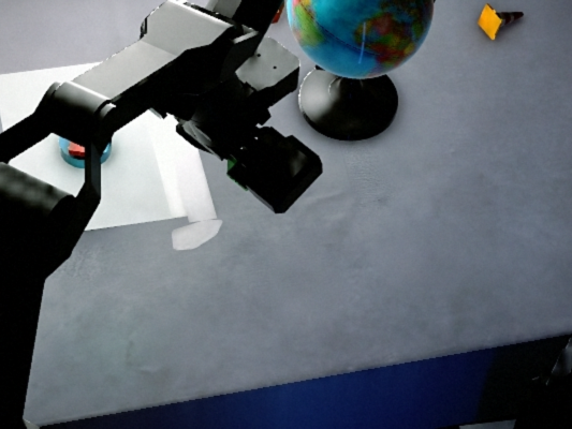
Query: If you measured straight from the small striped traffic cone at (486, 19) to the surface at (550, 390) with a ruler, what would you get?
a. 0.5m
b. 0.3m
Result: a
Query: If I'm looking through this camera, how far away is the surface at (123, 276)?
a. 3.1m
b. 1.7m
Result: b
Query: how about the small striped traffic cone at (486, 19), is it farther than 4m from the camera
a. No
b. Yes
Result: a
